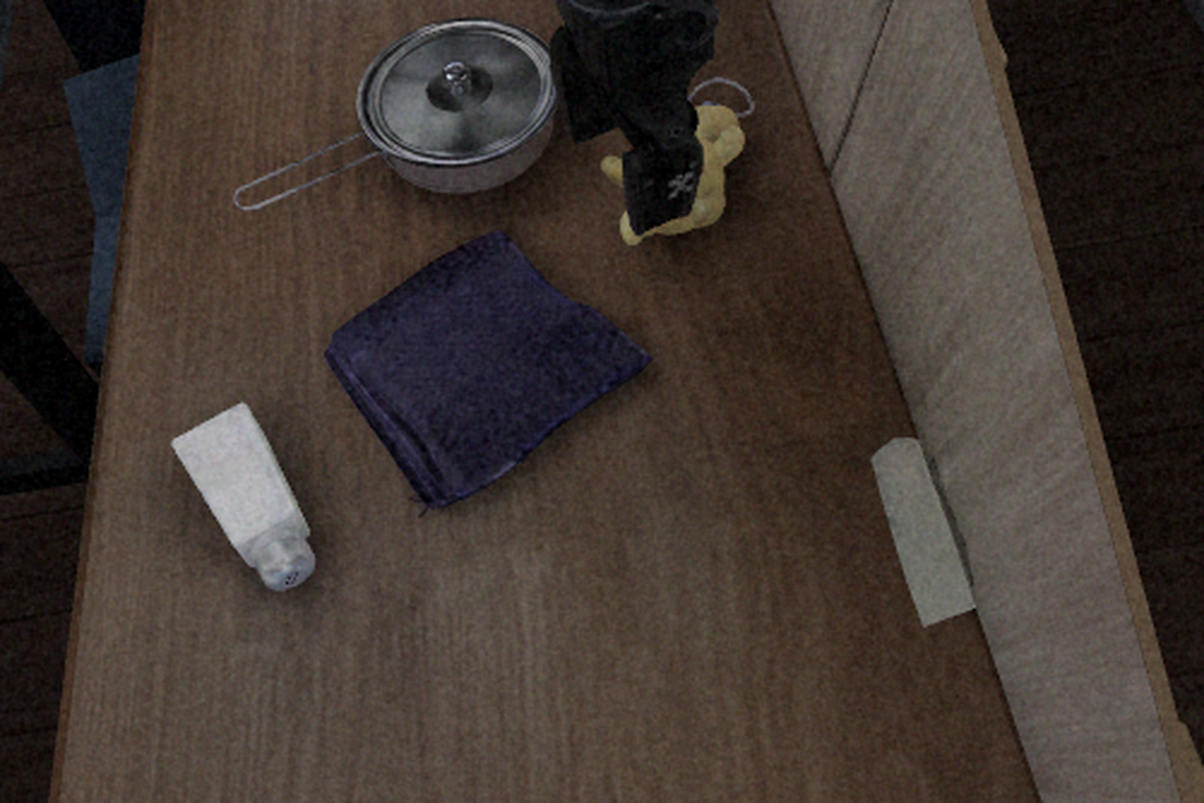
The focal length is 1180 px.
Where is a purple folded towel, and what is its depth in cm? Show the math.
Location: (438, 342)
Opposite edges: (375, 435), (566, 298)
Size in the image = sqrt((566 - 375)^2 + (435 - 298)^2) = 235 px
Actual size: about 10.4 cm
Distance from the camera = focal length * actual size / size in the image = 1180 * 10.4 / 235 = 52.2 cm
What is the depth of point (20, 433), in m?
1.354
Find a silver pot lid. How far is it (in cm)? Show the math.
Location: (493, 66)
Opposite edges: (370, 92), (552, 92)
Size in the image = 552 - 370 = 182 px
Actual size: about 9.0 cm
Distance from the camera = focal length * actual size / size in the image = 1180 * 9.0 / 182 = 58.4 cm
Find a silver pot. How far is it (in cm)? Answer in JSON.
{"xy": [505, 167], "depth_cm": 56.3}
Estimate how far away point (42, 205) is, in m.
1.544
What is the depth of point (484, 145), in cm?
55.4
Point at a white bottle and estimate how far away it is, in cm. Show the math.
Location: (239, 482)
Opposite edges: (206, 421), (303, 581)
Size in the image = sqrt((303 - 206)^2 + (581 - 421)^2) = 187 px
Actual size: about 7.7 cm
Distance from the camera = focal length * actual size / size in the image = 1180 * 7.7 / 187 = 48.6 cm
